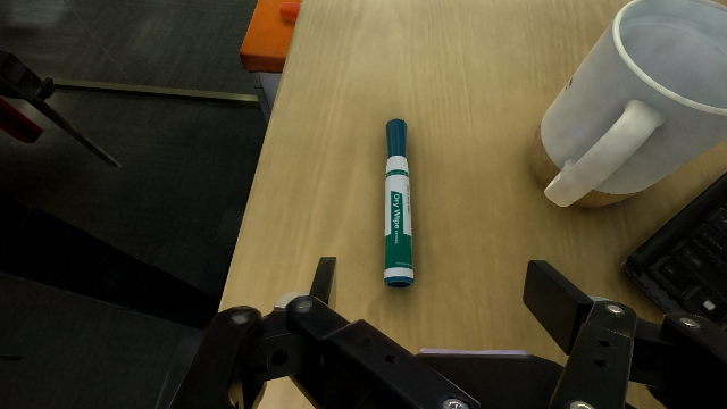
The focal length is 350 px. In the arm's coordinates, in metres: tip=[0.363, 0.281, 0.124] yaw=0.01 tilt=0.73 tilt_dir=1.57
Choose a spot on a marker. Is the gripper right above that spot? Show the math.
Marker: pixel (400, 264)
Where the gripper would land: (406, 294)
Error right in the image ≈ -0.007 m
Error up in the image ≈ 0.015 m
Image right, in the arm's axes = (cos(yaw), sin(yaw)) = (cos(0.01), sin(0.01)) = (1.000, 0.010)
Image up, in the arm's axes = (-sin(yaw), cos(yaw)) = (-0.010, 1.000)
Move = error right * image right + error up * image up = -0.007 * (1.000, 0.010) + 0.015 * (-0.010, 1.000) = (-0.007, 0.015) m
Target = tip + move = (0.363, 0.281) + (-0.007, 0.015) = (0.356, 0.296) m
Distance to move = sqrt((-0.007)^2 + 0.015^2) = 0.017 m
Lined up (within 0.02 m)? 0.017 < 0.02, so yes
